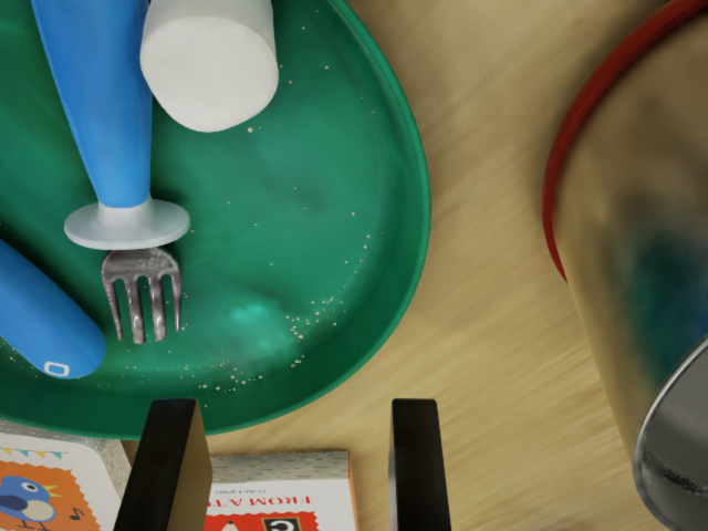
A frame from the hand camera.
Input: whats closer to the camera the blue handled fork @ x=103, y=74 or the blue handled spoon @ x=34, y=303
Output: the blue handled fork
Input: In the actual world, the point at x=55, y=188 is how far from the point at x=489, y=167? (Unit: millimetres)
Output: 121 mm
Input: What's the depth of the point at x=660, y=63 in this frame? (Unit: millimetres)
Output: 146 mm
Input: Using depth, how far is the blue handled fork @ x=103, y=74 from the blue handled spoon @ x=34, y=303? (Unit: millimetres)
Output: 82 mm
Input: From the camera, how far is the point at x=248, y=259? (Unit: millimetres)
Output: 208 mm
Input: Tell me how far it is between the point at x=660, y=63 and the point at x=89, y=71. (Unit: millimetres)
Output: 123 mm
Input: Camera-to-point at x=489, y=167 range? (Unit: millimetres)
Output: 190 mm
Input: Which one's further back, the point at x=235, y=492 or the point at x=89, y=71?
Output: the point at x=235, y=492
